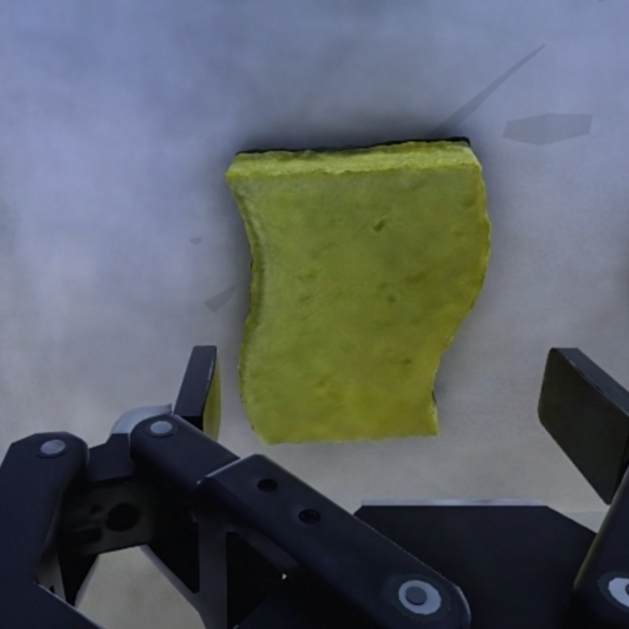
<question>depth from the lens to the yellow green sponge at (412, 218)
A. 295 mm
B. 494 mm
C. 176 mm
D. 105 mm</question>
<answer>C</answer>
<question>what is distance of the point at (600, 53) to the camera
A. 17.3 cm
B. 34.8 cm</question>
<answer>A</answer>
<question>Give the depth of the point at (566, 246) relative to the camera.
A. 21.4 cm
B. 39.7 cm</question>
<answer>A</answer>
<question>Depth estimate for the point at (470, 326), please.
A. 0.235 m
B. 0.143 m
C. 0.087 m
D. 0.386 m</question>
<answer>A</answer>
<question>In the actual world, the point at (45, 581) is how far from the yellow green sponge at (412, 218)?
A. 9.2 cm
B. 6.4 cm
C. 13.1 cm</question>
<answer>C</answer>
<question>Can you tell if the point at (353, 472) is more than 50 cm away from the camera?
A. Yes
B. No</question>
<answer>B</answer>
